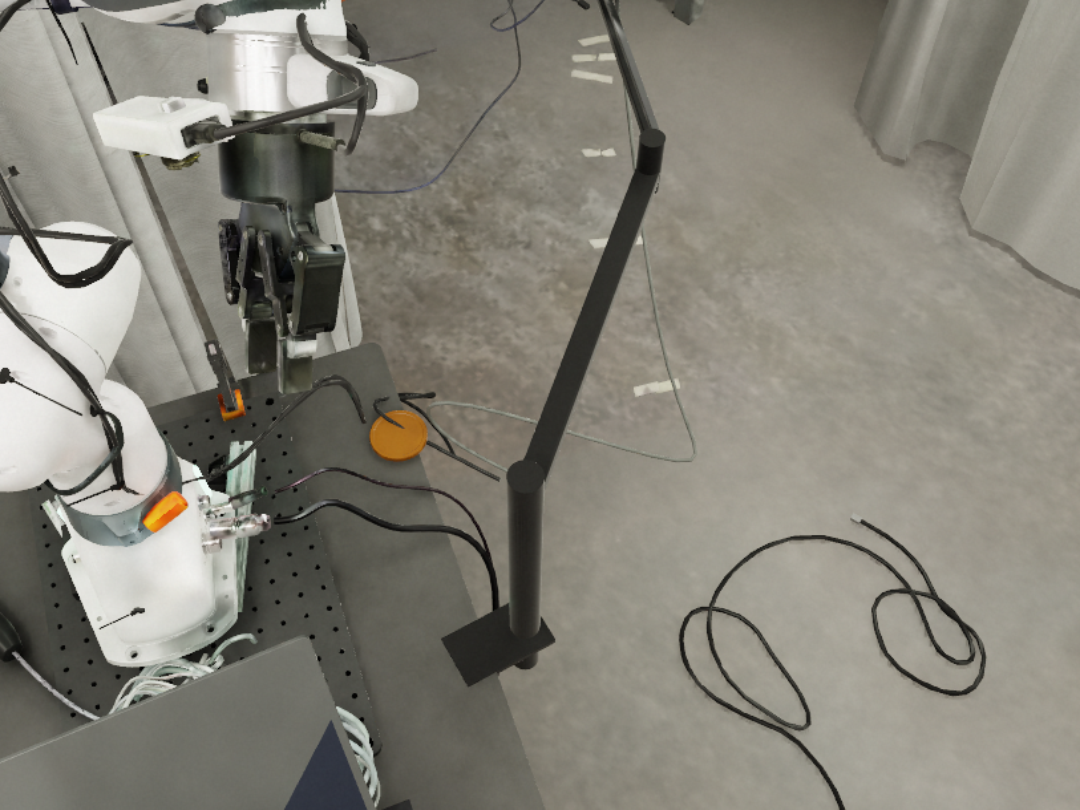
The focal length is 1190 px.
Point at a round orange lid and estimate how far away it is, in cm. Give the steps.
Pixel: (397, 445)
Endpoints: (369, 436), (427, 436)
Apparent size = 427 − 369 = 58 px
Physical size ≈ 6.8 cm
Depth = focal length × physical size / apparent size = 1190 × 6.8 / 58 = 139.5 cm
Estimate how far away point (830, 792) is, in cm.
198.5
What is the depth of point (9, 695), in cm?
125.3
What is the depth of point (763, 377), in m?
2.44
